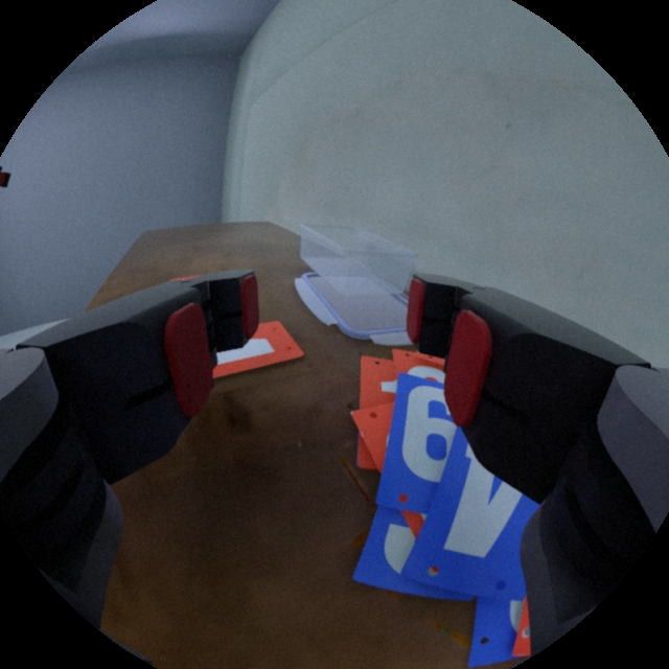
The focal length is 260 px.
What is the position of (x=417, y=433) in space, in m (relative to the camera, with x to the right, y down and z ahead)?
(0.066, 0.079, 0.190)

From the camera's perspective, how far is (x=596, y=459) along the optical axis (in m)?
0.03

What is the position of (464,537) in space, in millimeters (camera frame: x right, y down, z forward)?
(78, 122, 109)

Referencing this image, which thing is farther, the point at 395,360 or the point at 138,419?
the point at 395,360

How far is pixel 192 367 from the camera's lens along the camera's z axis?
0.241ft

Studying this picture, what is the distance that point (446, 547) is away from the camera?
0.352 feet

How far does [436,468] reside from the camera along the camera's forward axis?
16.3 cm

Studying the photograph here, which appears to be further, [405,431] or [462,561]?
[405,431]

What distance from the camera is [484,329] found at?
0.06 m

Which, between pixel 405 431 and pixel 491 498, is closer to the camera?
pixel 491 498

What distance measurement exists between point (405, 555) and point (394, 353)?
21.7 centimetres

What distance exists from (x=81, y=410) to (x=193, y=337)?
43 mm

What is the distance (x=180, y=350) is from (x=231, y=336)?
2.55 inches

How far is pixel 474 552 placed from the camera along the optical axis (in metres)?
0.10

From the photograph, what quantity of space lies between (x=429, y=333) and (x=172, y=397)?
11.6 cm

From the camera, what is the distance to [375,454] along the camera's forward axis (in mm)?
174

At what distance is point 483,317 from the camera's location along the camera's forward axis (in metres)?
0.07
